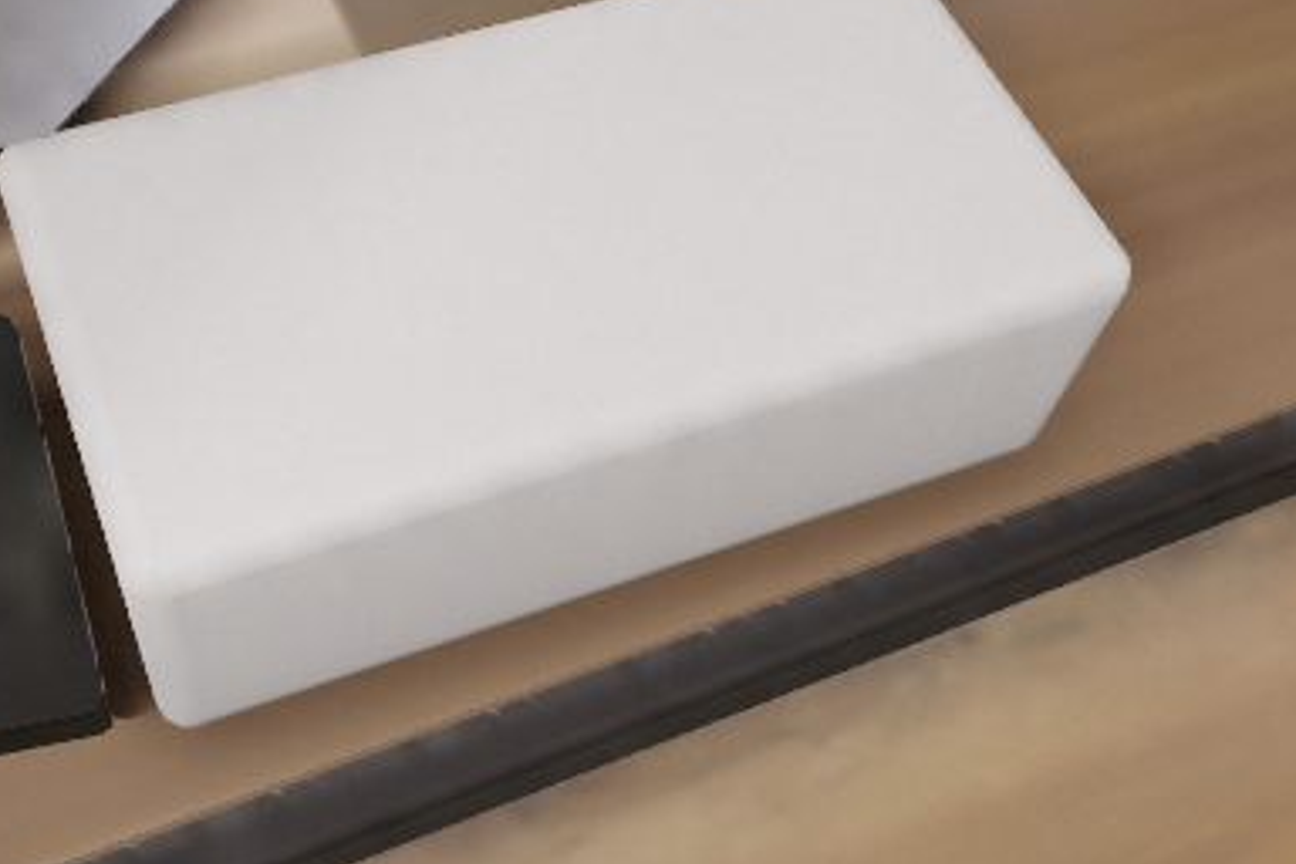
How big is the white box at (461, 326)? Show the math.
Physical size ≈ 13.7 cm
Edge pixels: (78, 443), (1045, 148)
Size in pixels = √((1045 − 78)² + (443 − 148)²) = 1011 px
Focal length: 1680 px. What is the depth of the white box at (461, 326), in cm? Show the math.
Depth = focal length × physical size ÷ size in pixels = 1680 × 13.7 ÷ 1011 = 22.8 cm
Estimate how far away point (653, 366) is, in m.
0.212
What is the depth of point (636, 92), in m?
0.237
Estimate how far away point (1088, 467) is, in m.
0.265
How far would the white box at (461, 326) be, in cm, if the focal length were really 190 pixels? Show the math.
Depth = focal length × physical size ÷ size in pixels = 190 × 13.7 ÷ 1011 = 2.6 cm
